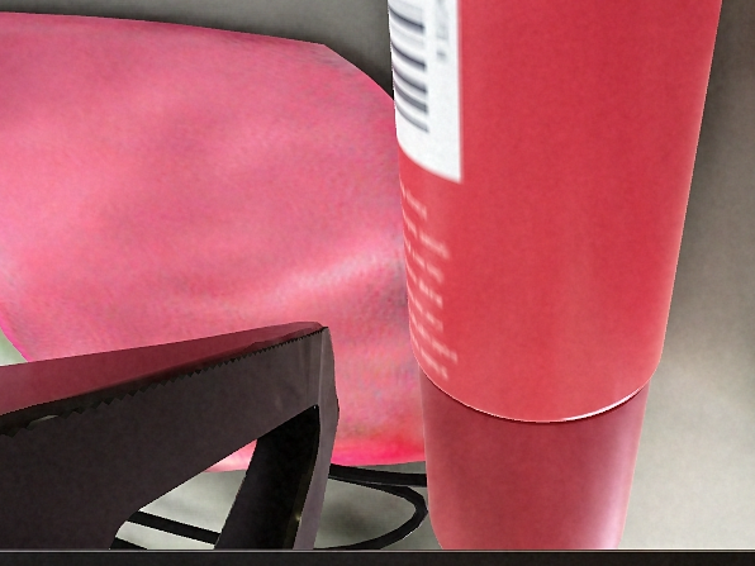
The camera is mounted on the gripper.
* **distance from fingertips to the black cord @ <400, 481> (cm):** 5
